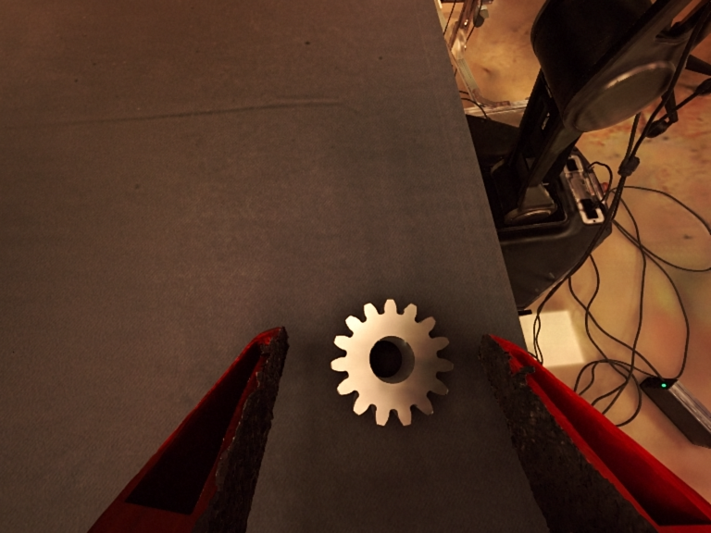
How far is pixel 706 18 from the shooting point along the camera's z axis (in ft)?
1.00

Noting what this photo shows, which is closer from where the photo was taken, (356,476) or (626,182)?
(356,476)

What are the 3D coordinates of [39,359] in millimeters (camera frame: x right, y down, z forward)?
(-134, 40, 123)

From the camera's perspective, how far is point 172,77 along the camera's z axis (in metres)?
0.17

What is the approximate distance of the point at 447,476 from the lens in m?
0.11

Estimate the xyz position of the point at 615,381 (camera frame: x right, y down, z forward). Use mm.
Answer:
(866, 384, 966)

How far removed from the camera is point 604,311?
1.04 meters

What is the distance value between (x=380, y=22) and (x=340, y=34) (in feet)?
0.09

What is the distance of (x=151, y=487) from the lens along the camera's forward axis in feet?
0.16

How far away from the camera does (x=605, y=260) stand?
43.09 inches

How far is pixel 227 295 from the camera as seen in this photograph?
132mm

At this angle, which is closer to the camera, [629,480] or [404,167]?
[629,480]

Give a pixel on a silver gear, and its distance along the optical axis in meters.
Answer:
(361, 372), 0.099 meters

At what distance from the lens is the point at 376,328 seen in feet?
0.34

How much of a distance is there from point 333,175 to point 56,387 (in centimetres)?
15.2

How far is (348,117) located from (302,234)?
0.07 meters

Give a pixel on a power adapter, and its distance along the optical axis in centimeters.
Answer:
(690, 417), 86.4 centimeters

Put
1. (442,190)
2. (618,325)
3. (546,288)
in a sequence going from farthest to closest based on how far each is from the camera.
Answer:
(618,325), (546,288), (442,190)

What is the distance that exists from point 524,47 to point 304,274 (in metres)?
1.88
